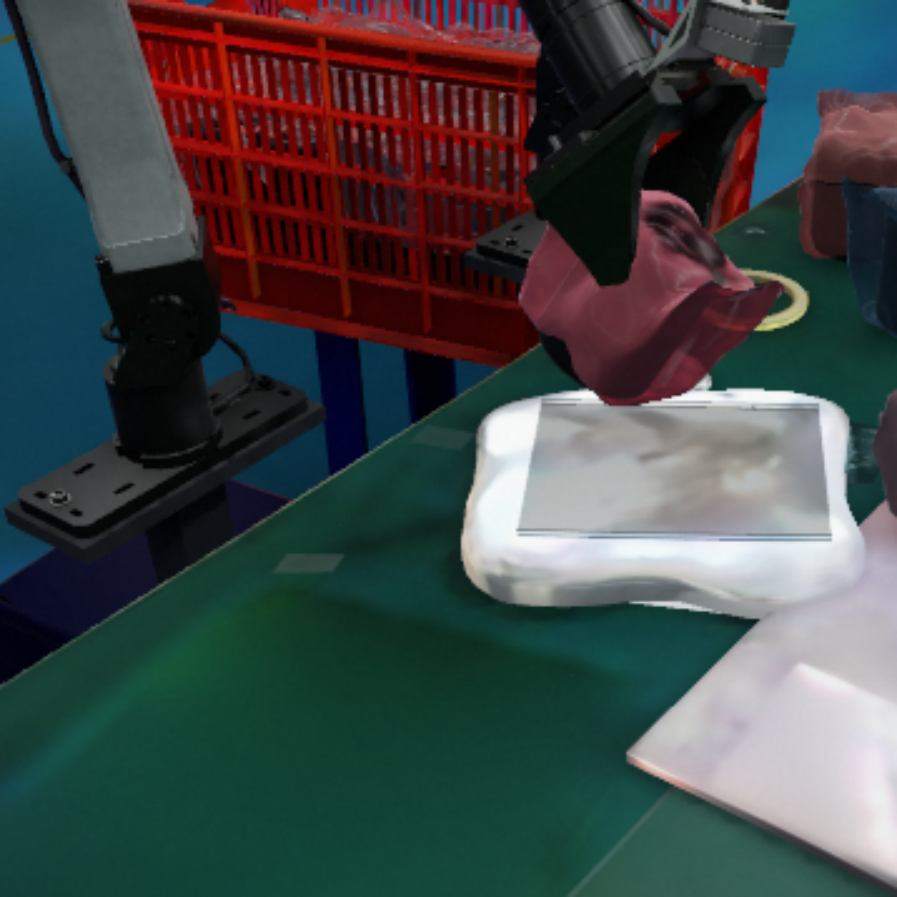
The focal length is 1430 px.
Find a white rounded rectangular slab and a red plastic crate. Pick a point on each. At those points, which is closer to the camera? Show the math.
White rounded rectangular slab: pixel (735, 489), depth ≈ 90.8 cm
Red plastic crate: pixel (224, 41), depth ≈ 147.8 cm
Comparison: 90.8 < 147.8
Closer to the camera: white rounded rectangular slab
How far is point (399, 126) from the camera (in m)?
1.483
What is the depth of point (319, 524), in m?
0.930
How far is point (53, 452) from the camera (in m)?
2.420
